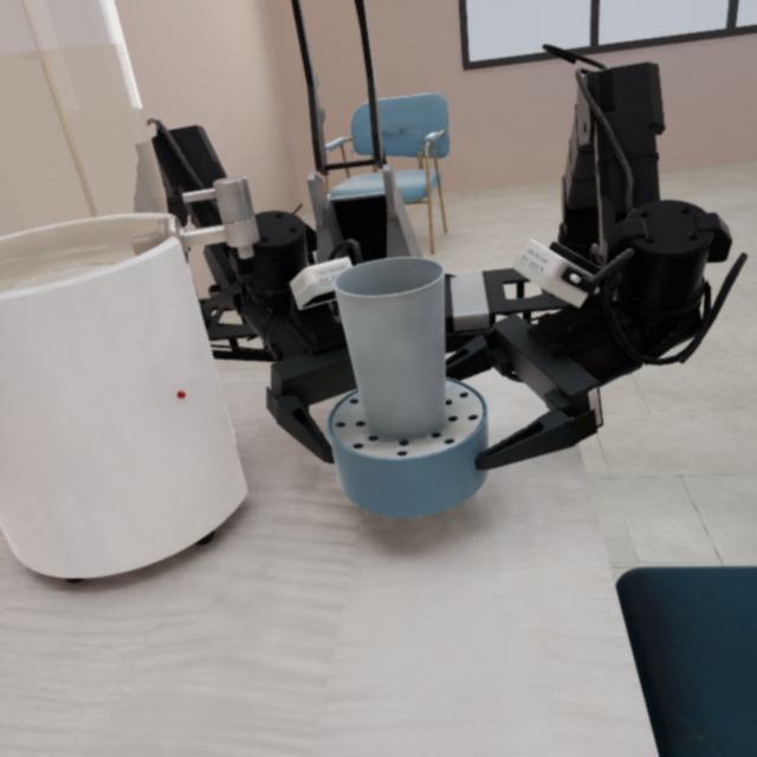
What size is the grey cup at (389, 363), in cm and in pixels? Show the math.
Real span ≈ 12.7 cm
Edges: (389, 258), (389, 437)
Apparent span = 437 - 258 = 179 px
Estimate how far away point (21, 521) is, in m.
0.468
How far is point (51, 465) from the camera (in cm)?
43.8
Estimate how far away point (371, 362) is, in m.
0.429
